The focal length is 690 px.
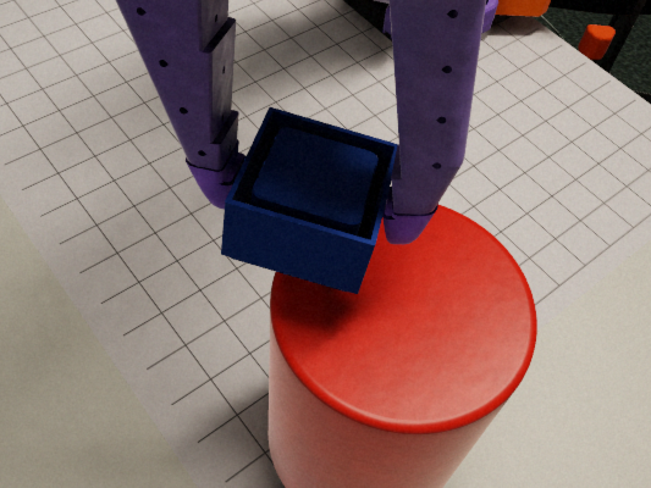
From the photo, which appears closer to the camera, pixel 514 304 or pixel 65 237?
pixel 514 304

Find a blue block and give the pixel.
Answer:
(291, 192)

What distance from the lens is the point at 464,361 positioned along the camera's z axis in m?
0.16

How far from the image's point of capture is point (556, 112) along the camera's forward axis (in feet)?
1.15

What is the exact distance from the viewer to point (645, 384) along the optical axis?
26.8 centimetres

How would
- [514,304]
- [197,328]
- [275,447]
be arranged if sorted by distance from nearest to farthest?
[514,304]
[275,447]
[197,328]

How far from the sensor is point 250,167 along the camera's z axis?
150 millimetres

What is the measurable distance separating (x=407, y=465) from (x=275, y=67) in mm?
238

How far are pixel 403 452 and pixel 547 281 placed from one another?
0.15m

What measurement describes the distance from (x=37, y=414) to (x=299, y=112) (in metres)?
0.18

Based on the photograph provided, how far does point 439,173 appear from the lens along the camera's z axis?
5.21 inches

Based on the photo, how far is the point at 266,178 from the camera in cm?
14.4

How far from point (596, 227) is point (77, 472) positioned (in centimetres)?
23.5

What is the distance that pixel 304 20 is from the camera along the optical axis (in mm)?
378

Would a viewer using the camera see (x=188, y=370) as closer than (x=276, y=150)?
No

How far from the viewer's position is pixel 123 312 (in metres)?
0.27

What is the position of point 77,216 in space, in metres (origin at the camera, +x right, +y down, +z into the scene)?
(-0.104, -0.012, 0.294)

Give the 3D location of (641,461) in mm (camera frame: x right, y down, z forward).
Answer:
(115, 80, 250)
